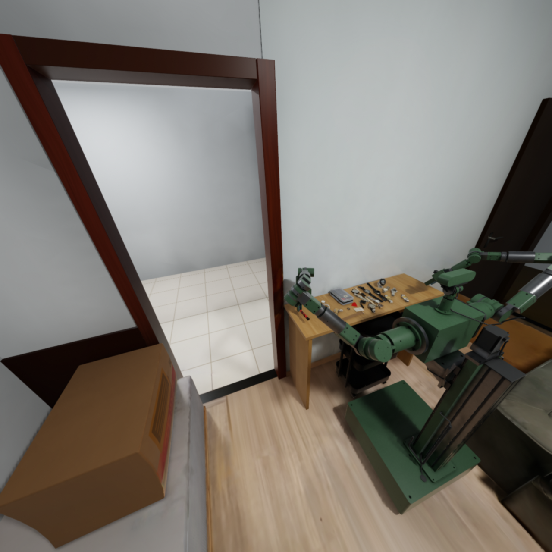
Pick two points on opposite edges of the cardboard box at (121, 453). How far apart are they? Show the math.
Real span ≈ 60.6 cm
Endpoints: (51, 410), (166, 481)
Span in the image = √((166 − 51)² + (481 − 410)²) = 135 px
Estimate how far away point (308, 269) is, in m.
1.168
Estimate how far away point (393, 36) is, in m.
0.945
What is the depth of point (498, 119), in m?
1.368
